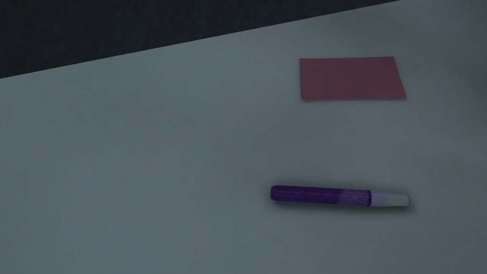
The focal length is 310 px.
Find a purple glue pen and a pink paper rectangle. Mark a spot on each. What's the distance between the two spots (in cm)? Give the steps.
Purple glue pen: at (301, 193), depth ≈ 29.1 cm
Pink paper rectangle: at (341, 75), depth ≈ 39.8 cm
Gap in the image plane ≈ 14.5 cm
Depth gap = 39.8 - 29.1 = 10.7 cm
Straight-line distance = sqrt(gap in the image plane^2 + depth gap^2) = sqrt(14.5^2 + 10.7^2) = 18.0 cm
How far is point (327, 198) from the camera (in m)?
0.288
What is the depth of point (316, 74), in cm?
40.2
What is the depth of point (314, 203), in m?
0.293
